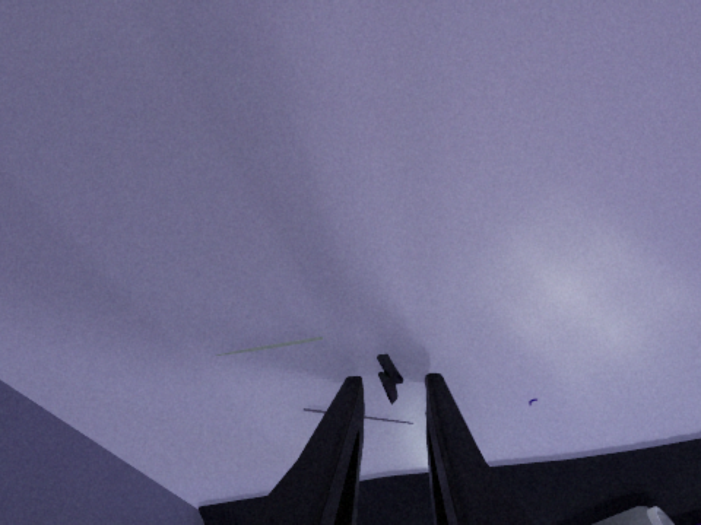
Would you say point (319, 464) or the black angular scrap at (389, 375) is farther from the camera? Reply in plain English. In terms of distance to the camera, between point (319, 464) and the black angular scrap at (389, 375) the larger belongs to the black angular scrap at (389, 375).
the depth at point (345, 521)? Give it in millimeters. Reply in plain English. From the viewpoint of this photo, point (345, 521) is 74mm away.
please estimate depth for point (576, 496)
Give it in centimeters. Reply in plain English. The estimated depth of point (576, 496) from the camera is 12.3cm.
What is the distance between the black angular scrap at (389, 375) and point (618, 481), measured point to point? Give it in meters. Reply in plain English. The 3D distance between the black angular scrap at (389, 375) and point (618, 481) comes to 0.126m.
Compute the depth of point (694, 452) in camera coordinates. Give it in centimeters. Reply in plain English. The range from the camera to point (694, 452) is 9.9cm.
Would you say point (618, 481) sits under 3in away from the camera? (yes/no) no
